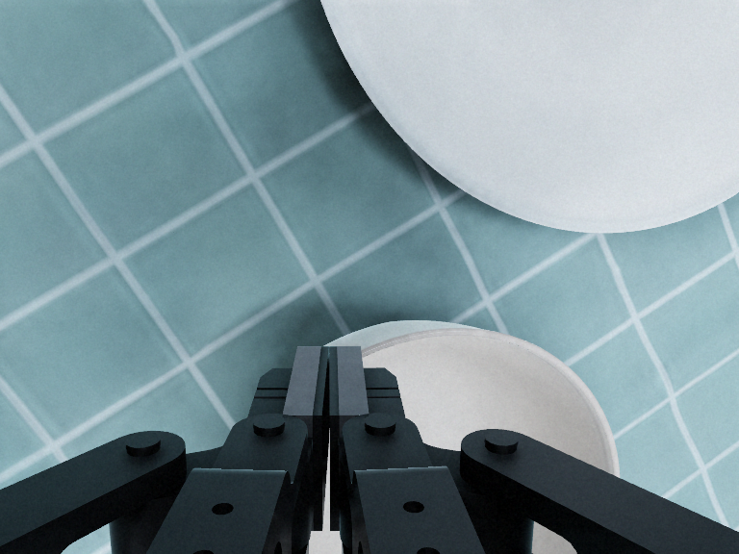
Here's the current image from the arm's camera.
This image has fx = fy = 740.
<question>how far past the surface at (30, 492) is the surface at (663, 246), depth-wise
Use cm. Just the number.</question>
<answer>17.2</answer>
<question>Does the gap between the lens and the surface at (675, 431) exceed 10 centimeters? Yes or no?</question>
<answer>Yes</answer>
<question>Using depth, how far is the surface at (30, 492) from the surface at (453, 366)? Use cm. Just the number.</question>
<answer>16.3</answer>
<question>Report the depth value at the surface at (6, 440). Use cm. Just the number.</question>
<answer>21.8</answer>
